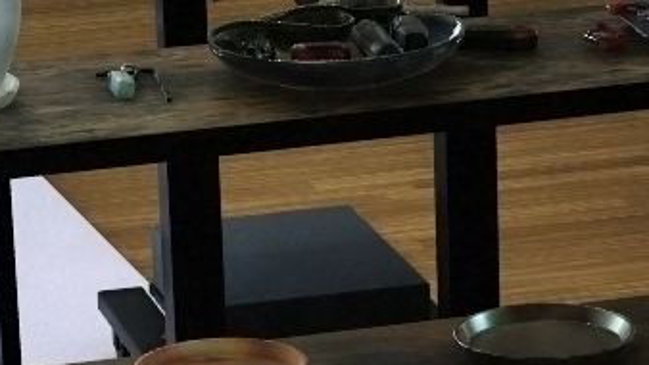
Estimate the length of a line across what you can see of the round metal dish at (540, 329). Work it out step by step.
Real size ~ 20.0 cm
Opposite edges: (455, 340), (633, 340)
Apparent size = 633 - 455 = 178 px
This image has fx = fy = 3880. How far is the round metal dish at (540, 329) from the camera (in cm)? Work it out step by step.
Distance = focal length * real size / apparent size = 3880 * 20.0 / 178 = 436.0 cm
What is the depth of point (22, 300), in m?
5.982
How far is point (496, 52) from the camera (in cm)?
425.6
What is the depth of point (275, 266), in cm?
540.2
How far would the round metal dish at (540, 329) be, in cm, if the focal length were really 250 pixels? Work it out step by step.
Distance = focal length * real size / apparent size = 250 * 20.0 / 178 = 28.1 cm
